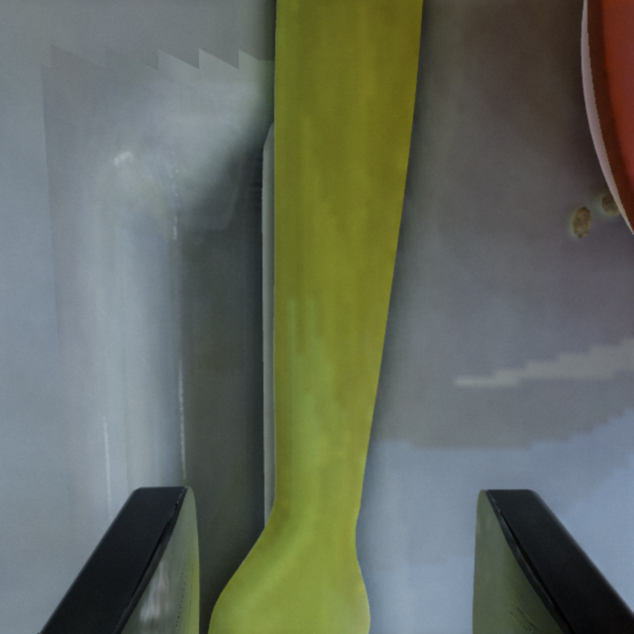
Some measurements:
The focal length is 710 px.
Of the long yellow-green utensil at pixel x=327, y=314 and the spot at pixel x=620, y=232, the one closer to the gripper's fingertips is the long yellow-green utensil.
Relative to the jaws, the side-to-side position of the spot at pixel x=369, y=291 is 6 millimeters to the right.
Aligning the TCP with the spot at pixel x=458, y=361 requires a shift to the right.
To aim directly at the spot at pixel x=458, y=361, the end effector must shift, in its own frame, up.
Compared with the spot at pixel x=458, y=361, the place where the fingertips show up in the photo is lower.
